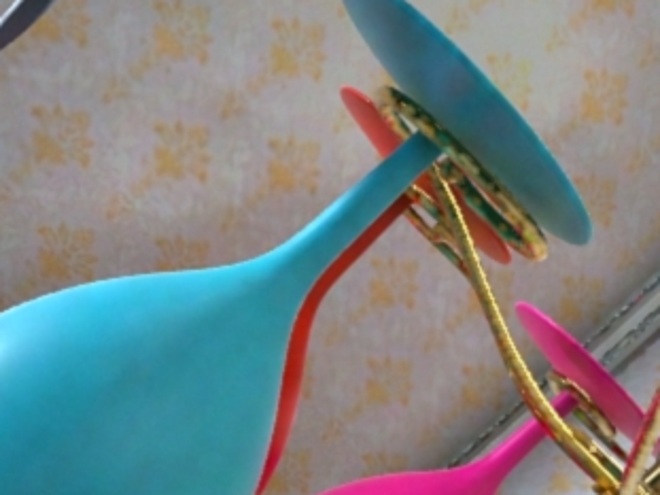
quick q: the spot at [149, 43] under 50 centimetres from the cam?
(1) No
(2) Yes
(1)
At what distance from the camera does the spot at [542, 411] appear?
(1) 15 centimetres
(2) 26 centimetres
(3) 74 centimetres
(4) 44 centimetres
(2)
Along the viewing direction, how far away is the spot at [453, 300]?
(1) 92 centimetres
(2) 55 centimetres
(1)
